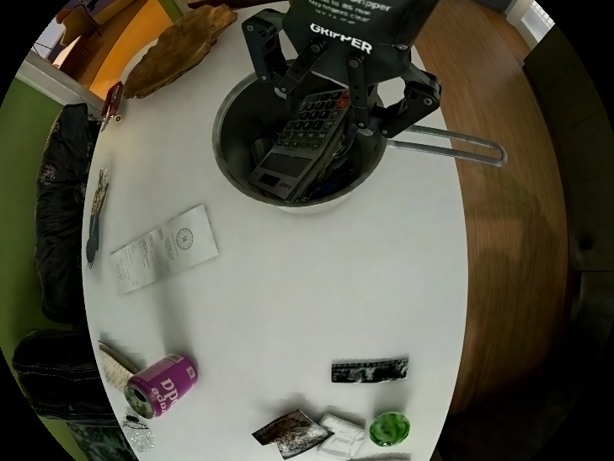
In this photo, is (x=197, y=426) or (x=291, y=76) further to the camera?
(x=197, y=426)

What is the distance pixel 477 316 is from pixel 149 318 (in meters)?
1.394

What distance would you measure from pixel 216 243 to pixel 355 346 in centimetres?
23.9

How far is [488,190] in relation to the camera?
97.4 centimetres

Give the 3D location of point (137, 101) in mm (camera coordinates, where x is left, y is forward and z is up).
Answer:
(383, 345, 292)

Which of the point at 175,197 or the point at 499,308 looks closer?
the point at 175,197

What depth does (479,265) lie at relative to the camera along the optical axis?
94.6 centimetres

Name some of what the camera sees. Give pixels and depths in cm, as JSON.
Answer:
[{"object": "white paper", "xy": [187, 233], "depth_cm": 30.2}, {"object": "wooden bowl", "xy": [188, 35], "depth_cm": 33.0}, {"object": "dark snack bar", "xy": [381, 370], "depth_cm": 26.2}]

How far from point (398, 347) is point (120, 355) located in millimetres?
509

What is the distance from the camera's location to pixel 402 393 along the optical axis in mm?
259

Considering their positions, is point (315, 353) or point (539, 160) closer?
point (315, 353)

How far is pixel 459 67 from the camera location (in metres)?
1.050

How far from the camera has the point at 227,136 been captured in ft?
0.730

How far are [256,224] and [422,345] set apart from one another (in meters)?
0.295

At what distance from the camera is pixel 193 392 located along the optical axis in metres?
0.281

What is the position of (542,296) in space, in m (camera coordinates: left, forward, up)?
(-1.618, 0.871, -0.456)

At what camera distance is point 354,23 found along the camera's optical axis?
0.211ft

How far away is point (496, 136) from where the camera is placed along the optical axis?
39.06 inches
